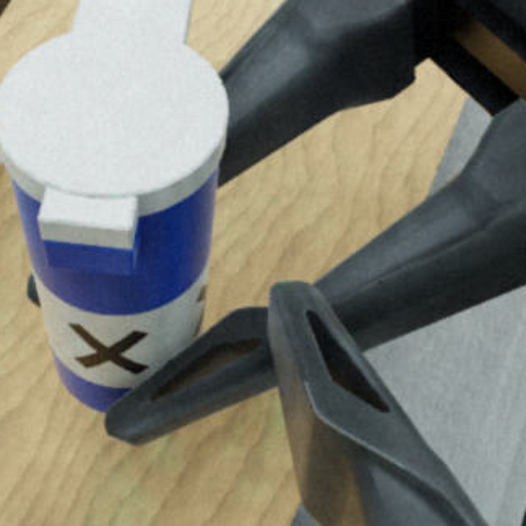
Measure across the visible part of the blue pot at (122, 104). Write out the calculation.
Physical size ≈ 2.5 cm
Edge pixels: (16, 202), (220, 158)
Apparent size = sqrt((220 - 16)^2 + (202 - 158)^2) = 209 px
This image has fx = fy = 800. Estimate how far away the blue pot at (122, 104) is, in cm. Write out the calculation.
Distance = focal length * physical size / apparent size = 800 * 2.5 / 209 = 9.6 cm
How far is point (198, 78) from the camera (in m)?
0.094
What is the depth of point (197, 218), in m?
0.097
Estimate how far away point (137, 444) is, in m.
0.125
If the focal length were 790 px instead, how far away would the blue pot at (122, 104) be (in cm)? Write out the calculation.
Distance = focal length * physical size / apparent size = 790 * 2.5 / 209 = 9.4 cm
